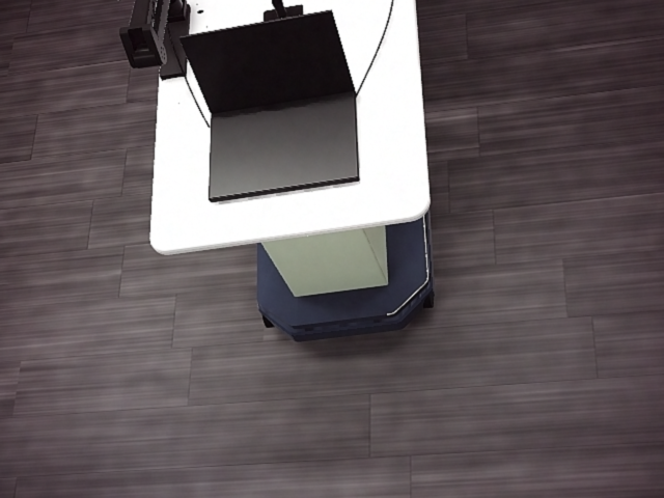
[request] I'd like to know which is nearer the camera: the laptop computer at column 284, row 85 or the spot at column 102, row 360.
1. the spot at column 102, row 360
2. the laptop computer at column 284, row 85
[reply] 2.
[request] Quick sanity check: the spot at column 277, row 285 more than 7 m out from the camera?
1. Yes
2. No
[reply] 2.
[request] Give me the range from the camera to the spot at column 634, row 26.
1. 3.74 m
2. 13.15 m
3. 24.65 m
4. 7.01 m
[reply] 1.
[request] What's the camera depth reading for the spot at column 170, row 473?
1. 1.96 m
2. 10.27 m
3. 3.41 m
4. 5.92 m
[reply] 3.
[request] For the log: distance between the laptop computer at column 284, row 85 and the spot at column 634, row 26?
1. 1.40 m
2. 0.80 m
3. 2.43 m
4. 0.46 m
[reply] 1.
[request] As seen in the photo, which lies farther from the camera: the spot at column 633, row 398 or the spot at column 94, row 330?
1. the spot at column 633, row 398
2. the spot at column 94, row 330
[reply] 2.
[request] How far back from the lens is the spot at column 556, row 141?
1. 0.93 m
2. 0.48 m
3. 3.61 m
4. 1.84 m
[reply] 3.
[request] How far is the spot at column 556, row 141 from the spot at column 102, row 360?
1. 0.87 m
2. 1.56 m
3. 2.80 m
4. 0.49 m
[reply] 2.
